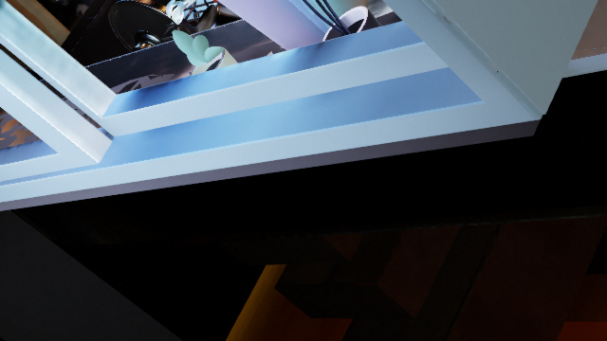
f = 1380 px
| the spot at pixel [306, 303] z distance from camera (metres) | 2.27 |
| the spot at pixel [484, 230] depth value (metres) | 2.57 |
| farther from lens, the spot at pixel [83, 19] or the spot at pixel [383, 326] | spot at pixel [383, 326] |
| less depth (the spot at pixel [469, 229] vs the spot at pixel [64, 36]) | spot at pixel [64, 36] |
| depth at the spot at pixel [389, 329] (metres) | 2.41 |
